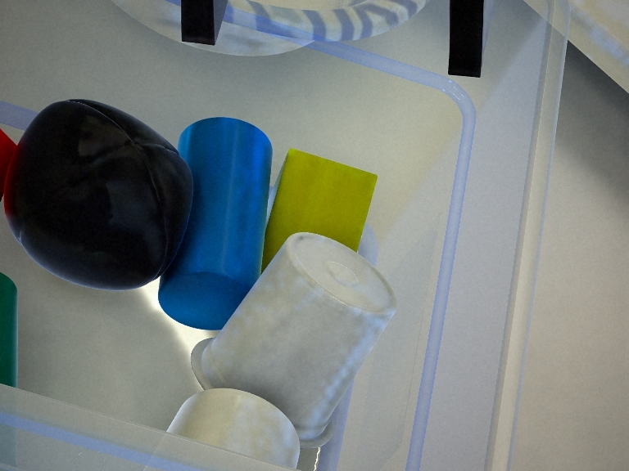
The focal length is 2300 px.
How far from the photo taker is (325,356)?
65.2cm

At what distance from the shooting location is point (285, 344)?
651 mm

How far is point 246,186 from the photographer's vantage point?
69.9cm

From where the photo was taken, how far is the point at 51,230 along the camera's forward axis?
659mm

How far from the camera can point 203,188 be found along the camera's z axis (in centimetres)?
69.6

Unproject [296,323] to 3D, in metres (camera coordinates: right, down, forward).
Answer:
(-0.005, 0.025, 0.648)

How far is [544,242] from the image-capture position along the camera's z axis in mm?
762

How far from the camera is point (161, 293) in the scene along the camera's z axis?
2.249 feet

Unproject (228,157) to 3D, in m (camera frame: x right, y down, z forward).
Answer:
(-0.026, -0.024, 0.702)

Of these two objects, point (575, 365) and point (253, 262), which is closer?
point (253, 262)

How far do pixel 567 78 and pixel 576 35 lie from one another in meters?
0.033

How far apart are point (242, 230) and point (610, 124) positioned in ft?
0.563

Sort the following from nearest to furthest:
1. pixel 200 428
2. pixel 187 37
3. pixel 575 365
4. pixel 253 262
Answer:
pixel 187 37 < pixel 200 428 < pixel 253 262 < pixel 575 365

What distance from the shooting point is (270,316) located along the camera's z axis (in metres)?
0.652

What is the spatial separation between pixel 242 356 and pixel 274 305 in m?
0.018

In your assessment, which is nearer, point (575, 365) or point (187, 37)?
point (187, 37)
